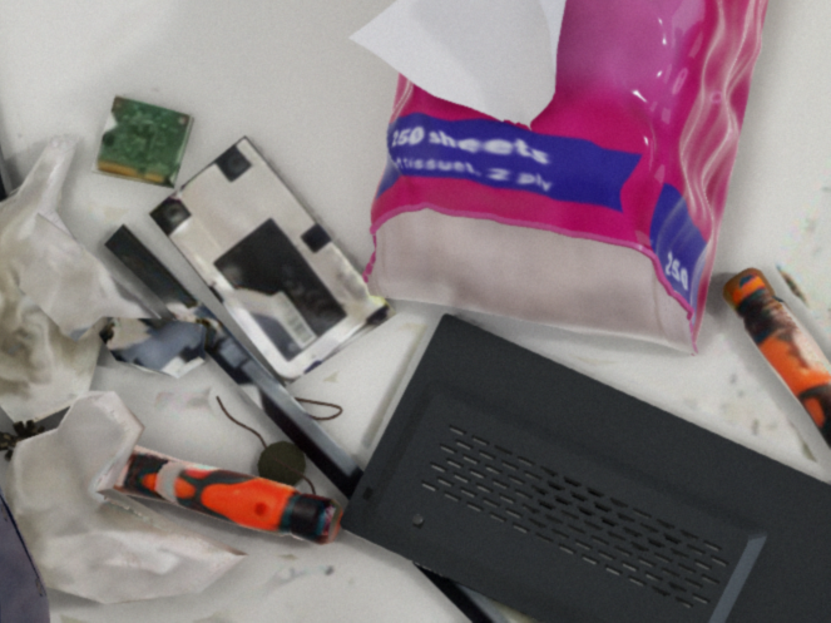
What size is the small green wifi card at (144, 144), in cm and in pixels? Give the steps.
Physical span ≈ 2.9 cm
Endpoints: (102, 132), (184, 156)
Apparent span = √((184 − 102)² + (156 − 132)²) = 85 px
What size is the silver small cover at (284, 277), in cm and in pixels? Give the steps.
Physical span ≈ 7.8 cm
Endpoints: (198, 171), (342, 349)
Apparent span = √((342 − 198)² + (349 − 171)²) = 229 px
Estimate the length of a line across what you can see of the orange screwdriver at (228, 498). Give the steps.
Physical span ≈ 1.6 cm
Endpoints: (222, 521), (236, 471)
Apparent span = √((236 − 222)² + (521 − 471)²) = 52 px
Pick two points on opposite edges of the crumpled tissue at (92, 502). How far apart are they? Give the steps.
Physical span ≈ 6.5 cm
Endpoints: (37, 435), (169, 596)
Apparent span = √((169 − 37)² + (596 − 435)²) = 208 px
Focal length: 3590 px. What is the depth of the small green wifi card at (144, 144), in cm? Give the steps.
Distance from the camera = focal length × physical span ÷ apparent span = 3590 × 2.9 ÷ 85 = 122.5 cm
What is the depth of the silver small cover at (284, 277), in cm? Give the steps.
Distance from the camera = focal length × physical span ÷ apparent span = 3590 × 7.8 ÷ 229 = 122.3 cm
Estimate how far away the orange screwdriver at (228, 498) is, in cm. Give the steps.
Distance from the camera = focal length × physical span ÷ apparent span = 3590 × 1.6 ÷ 52 = 110.5 cm
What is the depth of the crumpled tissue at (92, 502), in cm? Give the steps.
Distance from the camera = focal length × physical span ÷ apparent span = 3590 × 6.5 ÷ 208 = 112.2 cm
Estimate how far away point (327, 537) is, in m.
1.123
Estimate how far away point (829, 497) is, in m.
1.105
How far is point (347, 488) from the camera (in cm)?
113.5
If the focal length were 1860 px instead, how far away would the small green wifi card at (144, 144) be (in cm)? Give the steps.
Distance from the camera = focal length × physical span ÷ apparent span = 1860 × 2.9 ÷ 85 = 63.5 cm
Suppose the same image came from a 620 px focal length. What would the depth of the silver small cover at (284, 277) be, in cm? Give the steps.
Distance from the camera = focal length × physical span ÷ apparent span = 620 × 7.8 ÷ 229 = 21.1 cm
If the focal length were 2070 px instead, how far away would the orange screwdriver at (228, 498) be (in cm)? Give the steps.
Distance from the camera = focal length × physical span ÷ apparent span = 2070 × 1.6 ÷ 52 = 63.7 cm
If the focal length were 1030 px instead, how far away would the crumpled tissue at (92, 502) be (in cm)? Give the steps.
Distance from the camera = focal length × physical span ÷ apparent span = 1030 × 6.5 ÷ 208 = 32.2 cm
